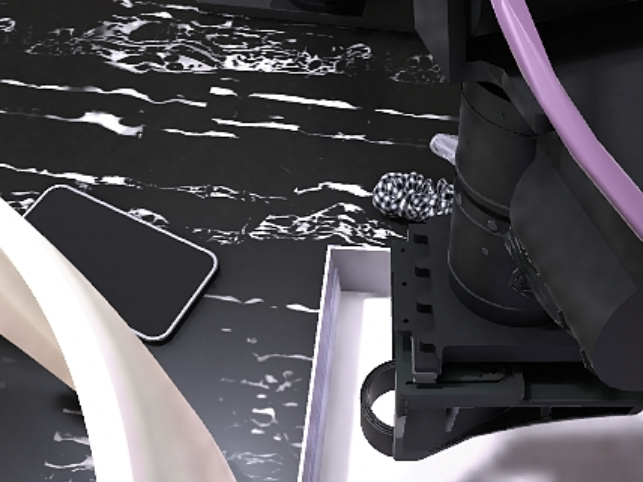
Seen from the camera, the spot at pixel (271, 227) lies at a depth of 0.614 meters.
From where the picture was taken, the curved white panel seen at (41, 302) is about 0.307 meters away.
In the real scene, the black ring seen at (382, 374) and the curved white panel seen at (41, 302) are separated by 0.172 meters, point to point.
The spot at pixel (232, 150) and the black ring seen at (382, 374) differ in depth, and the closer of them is the black ring seen at (382, 374).
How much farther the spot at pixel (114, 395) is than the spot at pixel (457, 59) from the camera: 0.044 meters.
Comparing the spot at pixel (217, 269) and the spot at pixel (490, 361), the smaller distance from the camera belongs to the spot at pixel (490, 361).
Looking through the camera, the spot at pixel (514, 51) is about 0.176 meters away.
